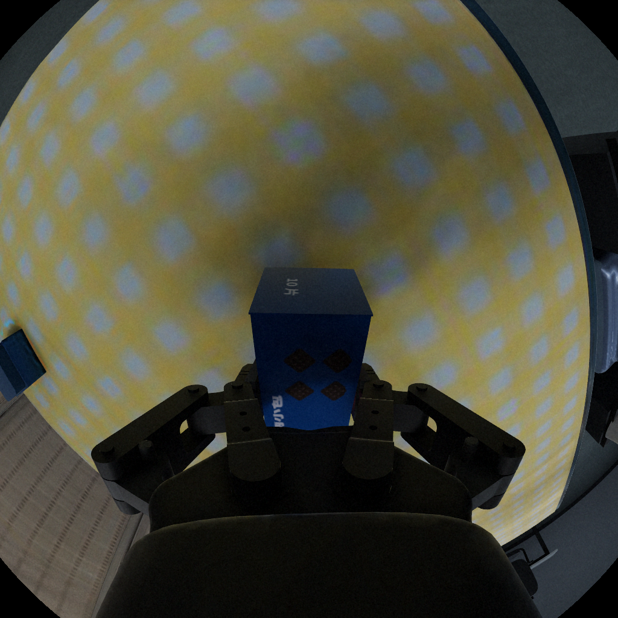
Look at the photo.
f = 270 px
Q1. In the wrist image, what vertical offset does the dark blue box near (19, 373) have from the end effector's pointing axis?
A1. Down by 43 millimeters

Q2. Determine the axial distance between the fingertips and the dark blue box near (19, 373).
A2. About 28 millimeters

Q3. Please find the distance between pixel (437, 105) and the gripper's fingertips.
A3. About 207 millimeters

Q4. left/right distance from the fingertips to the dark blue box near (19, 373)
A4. Left by 335 millimeters

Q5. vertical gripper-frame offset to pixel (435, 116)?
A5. Up by 173 millimeters

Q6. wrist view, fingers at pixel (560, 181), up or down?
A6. Up

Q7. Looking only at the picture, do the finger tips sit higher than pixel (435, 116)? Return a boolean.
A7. False

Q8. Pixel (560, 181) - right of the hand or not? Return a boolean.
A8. True

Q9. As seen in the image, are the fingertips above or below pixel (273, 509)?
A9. Above

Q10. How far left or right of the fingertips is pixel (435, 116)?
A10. Right by 92 millimeters

